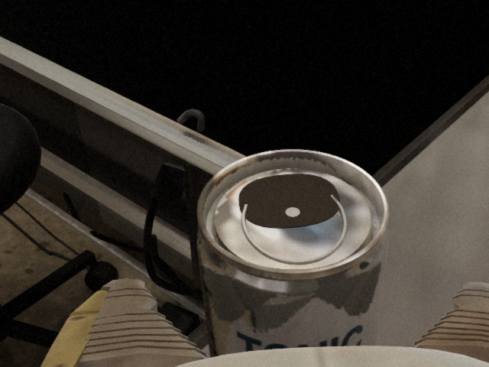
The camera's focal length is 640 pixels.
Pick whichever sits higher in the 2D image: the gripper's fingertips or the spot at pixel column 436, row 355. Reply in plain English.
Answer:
The gripper's fingertips are higher in the 2D image.
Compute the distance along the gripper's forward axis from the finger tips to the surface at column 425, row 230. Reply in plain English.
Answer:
Around 14.8 centimeters to go.
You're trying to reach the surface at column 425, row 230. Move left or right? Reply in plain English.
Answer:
Right!
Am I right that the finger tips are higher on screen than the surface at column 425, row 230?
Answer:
No.
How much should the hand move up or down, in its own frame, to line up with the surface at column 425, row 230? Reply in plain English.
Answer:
It's 1.8 centimeters down in the gripper's frame.
